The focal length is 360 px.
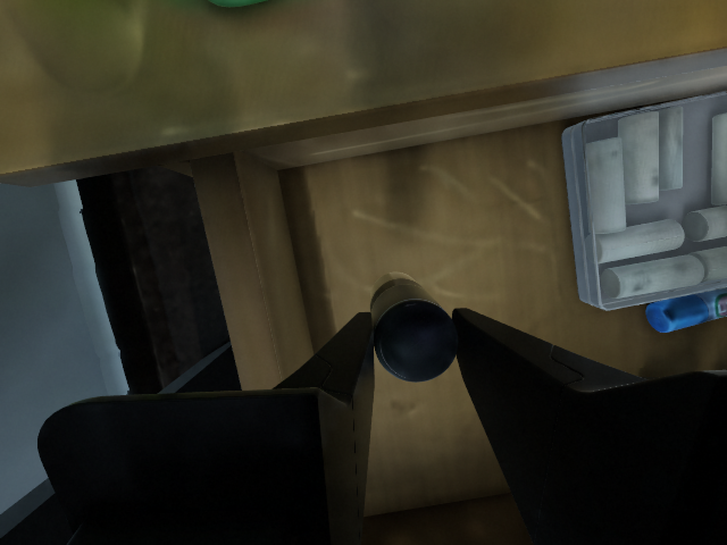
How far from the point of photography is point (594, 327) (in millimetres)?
220

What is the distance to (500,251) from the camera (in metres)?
0.212

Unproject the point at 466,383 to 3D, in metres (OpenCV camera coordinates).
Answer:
(0.028, 0.030, 0.098)

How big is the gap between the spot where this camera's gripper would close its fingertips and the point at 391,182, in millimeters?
116

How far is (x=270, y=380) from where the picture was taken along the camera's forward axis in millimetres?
146

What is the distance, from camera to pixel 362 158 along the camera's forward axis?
202mm

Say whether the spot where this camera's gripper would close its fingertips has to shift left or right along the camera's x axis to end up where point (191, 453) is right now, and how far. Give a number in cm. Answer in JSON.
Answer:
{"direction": "left", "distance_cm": 3.1}

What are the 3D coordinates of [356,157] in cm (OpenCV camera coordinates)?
(-0.4, -6.5, 20.2)

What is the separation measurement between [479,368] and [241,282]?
0.307 ft

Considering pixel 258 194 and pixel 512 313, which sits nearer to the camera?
pixel 258 194

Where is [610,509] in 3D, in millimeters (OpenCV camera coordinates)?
(35, 33, 51)

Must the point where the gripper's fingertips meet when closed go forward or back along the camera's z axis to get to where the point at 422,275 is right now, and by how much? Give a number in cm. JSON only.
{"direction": "forward", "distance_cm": 10.2}

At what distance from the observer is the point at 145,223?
70.2 centimetres

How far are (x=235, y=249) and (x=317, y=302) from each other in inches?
3.34

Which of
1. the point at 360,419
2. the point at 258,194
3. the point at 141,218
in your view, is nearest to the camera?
the point at 360,419

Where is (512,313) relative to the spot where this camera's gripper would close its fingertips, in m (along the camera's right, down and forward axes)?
(0.077, 0.008, 0.107)

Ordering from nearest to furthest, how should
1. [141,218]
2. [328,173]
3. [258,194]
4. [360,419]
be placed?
[360,419]
[258,194]
[328,173]
[141,218]

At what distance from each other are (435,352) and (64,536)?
295mm

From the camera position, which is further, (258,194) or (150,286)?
(150,286)

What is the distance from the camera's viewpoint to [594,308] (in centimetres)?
21.8

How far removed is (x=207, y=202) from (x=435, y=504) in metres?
0.232

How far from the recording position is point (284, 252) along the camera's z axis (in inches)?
7.39

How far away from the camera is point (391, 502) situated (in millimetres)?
238

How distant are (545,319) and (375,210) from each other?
0.122m

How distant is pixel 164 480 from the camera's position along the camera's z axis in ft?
0.126

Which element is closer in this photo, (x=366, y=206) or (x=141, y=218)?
(x=366, y=206)

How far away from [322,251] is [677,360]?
0.229 metres
